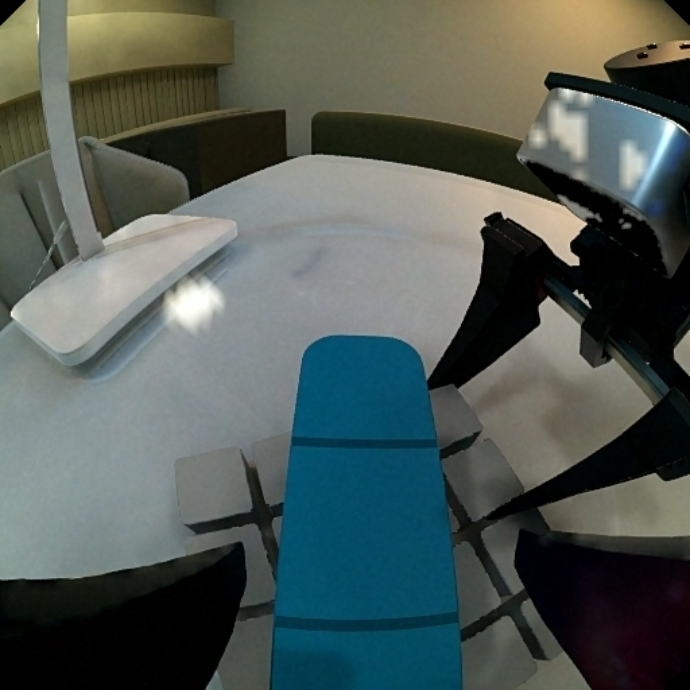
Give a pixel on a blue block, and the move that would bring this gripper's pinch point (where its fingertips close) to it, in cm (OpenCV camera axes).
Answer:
[357, 611], offset (-0.7, -0.8, -1.9)

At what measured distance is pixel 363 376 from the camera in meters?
0.07

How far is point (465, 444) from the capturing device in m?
0.13

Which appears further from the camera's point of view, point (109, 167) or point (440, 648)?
point (109, 167)

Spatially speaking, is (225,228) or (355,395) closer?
(355,395)

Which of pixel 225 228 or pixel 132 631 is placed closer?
pixel 132 631

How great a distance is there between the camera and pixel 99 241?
9.94 inches

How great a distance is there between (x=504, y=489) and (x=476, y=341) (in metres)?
0.06

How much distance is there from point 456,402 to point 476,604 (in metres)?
0.08

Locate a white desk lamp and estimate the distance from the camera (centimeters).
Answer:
(92,310), 18.7 centimeters

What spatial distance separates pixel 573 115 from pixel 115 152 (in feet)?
2.17

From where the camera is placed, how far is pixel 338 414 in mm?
62

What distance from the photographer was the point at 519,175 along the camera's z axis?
3.733 ft

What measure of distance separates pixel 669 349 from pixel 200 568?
156 mm

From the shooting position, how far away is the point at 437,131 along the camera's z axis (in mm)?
1161

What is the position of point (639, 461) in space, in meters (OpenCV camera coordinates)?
(0.093, 0.037, 0.067)

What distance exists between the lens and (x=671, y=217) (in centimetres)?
3.5

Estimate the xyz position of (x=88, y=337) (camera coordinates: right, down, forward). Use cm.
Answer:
(-16.9, -0.5, 16.6)

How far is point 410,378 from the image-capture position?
0.227ft
